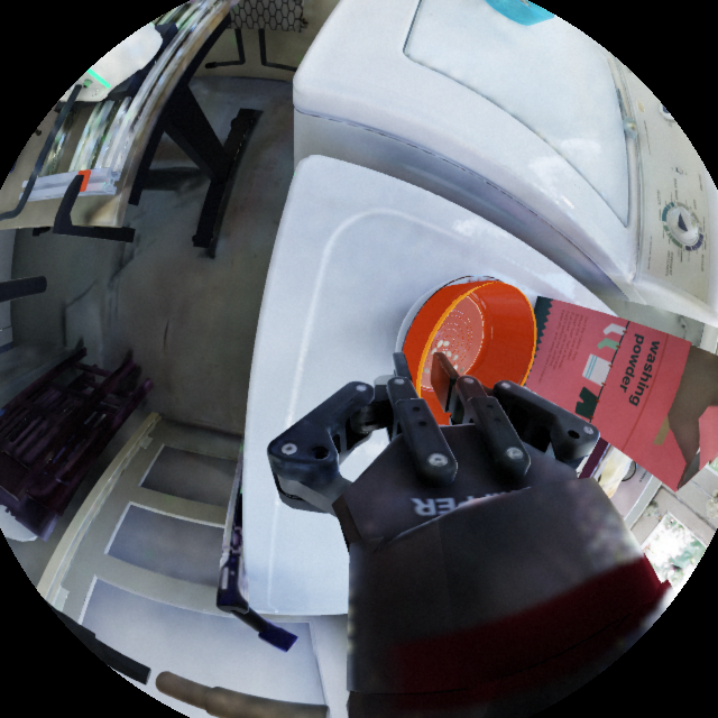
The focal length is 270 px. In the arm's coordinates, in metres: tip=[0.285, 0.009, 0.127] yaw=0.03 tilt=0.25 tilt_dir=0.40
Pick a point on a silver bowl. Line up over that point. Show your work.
Silver bowl: at (399, 346)
Where the gripper would land: (401, 353)
Offset right in the image ≈ -0.009 m
Offset up in the image ≈ 0.011 m
Image right, in the arm's axes = (cos(yaw), sin(yaw)) = (cos(0.03), sin(0.03)) = (1.000, 0.030)
Image up, in the arm's axes = (-sin(yaw), cos(yaw)) = (-0.030, 1.000)
Move = offset right * image right + offset up * image up = -0.009 * (1.000, 0.030) + 0.011 * (-0.030, 1.000) = (-0.009, 0.011) m
Target = tip + move = (0.285, 0.009) + (-0.009, 0.011) = (0.276, 0.020) m
Length of the move = sqrt((-0.009)^2 + 0.011^2) = 0.014 m
Lined up before moving (within 0.02 m)? 0.014 < 0.02, so yes
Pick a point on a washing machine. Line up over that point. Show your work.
Washing machine: at (508, 95)
Where the gripper would land: (401, 353)
Offset right in the image ≈ 0.146 m
Offset up in the image ≈ 0.286 m
Image right, in the arm's axes = (cos(yaw), sin(yaw)) = (cos(0.03), sin(0.03)) = (1.000, 0.030)
Image up, in the arm's axes = (-sin(yaw), cos(yaw)) = (-0.030, 1.000)
Move = offset right * image right + offset up * image up = 0.146 * (1.000, 0.030) + 0.286 * (-0.030, 1.000) = (0.137, 0.290) m
Target = tip + move = (0.285, 0.009) + (0.137, 0.290) = (0.422, 0.299) m
Length of the move = sqrt(0.137^2 + 0.290^2) = 0.321 m
Lined up before moving (within 0.02 m)? 0.321 >= 0.02, so no
